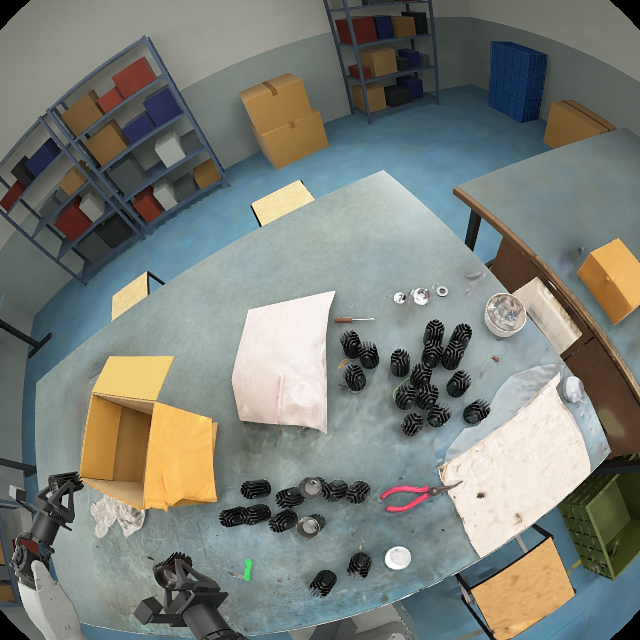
Query: The heat sink at x=369, y=355 is how far from the red pliers at x=439, y=489 in millimeters?
Result: 347 mm
Query: Compare the white sheet at x=534, y=462 with the cardboard box at x=144, y=461: which one is closer to the camera?
Result: the white sheet
Query: Estimate depth: the flat whitish package at x=292, y=354. In millimeters, please.
Result: 703 mm
Query: In terms of distance to the camera, which is greater: the heat sink at x=369, y=355 or the spot at pixel x=117, y=331?
Result: the spot at pixel x=117, y=331
Query: I'm trying to tell which is farther from the camera, the red pliers at x=439, y=489 or the white tub at x=509, y=311.
Result: the white tub
Query: Quick one: the spot at pixel x=461, y=383 or the spot at pixel x=420, y=231, which is farther out from the camera?
Result: the spot at pixel x=420, y=231
Query: How far into the scene is the metal framed stool at x=523, y=586, counting from the camera in millimeters?
Result: 504 mm
Query: Compute the depth of the spot at pixel x=600, y=224 in camera coordinates. In millimeters, please.
Result: 716 mm
